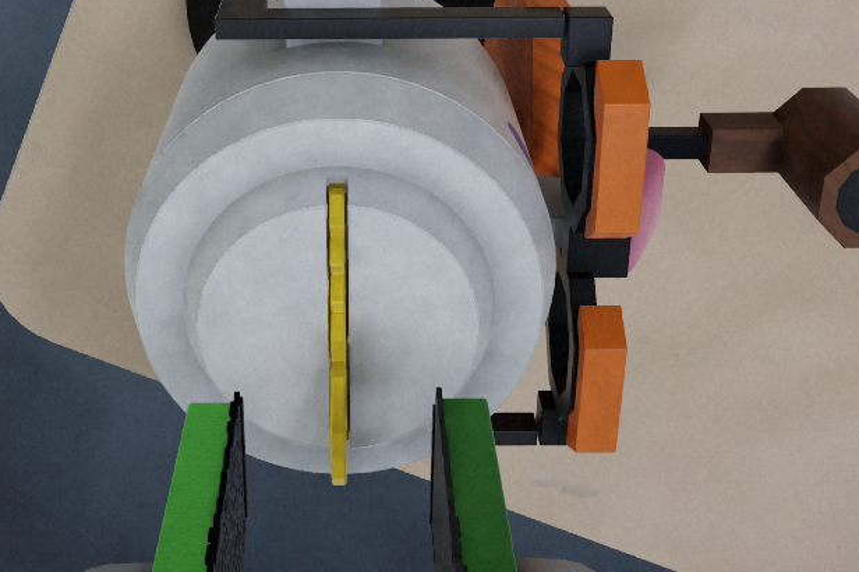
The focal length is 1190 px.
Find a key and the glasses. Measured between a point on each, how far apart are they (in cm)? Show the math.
Key: pixel (338, 366), depth ≈ 19.9 cm
Glasses: pixel (604, 225), depth ≈ 20.9 cm
Offset across the image ≈ 5.2 cm
Depth offset = 20.9 − 19.9 = 1.0 cm
Distance = √(offset across the image² + depth offset²) = √(5.2² + 1.0²) = 5.3 cm
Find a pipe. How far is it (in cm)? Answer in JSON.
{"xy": [855, 156], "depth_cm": 24.6}
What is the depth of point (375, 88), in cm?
20.2
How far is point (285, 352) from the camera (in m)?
0.204
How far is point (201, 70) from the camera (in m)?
0.242
